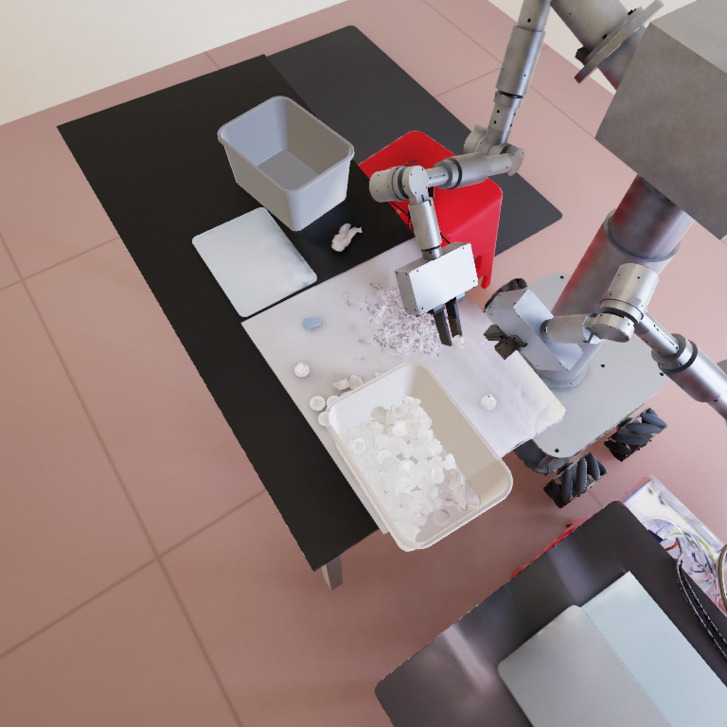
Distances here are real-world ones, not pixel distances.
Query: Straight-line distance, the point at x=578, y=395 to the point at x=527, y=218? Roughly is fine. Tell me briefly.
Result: 1.0 meters or so.
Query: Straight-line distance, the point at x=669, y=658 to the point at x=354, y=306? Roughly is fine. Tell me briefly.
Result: 0.8 meters or so.
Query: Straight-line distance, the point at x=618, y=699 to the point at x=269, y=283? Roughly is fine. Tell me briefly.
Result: 1.0 meters or so.
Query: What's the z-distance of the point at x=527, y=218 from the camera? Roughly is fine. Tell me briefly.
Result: Depth: 2.3 meters.
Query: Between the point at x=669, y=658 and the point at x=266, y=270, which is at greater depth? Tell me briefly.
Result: The point at x=266, y=270 is more distant.
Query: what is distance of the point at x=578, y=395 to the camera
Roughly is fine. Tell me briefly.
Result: I'd say 1.6 meters.
